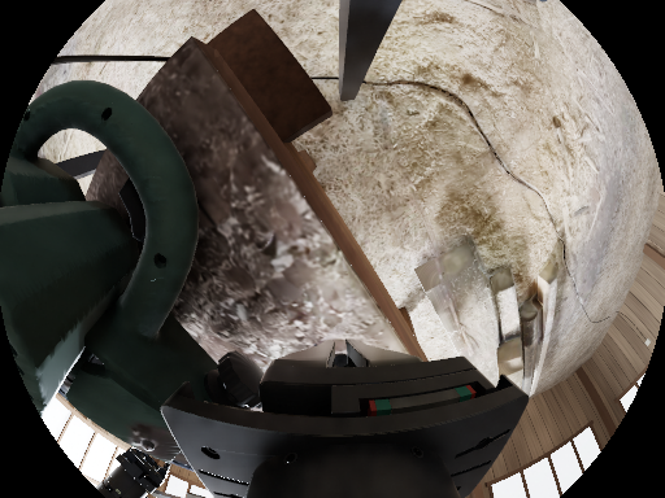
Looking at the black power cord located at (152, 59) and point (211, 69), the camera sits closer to point (211, 69).
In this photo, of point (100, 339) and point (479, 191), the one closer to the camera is point (100, 339).
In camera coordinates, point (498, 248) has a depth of 93 centimetres.
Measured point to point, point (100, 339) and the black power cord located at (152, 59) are 35 centimetres apart.
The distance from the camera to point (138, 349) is 9 centimetres.
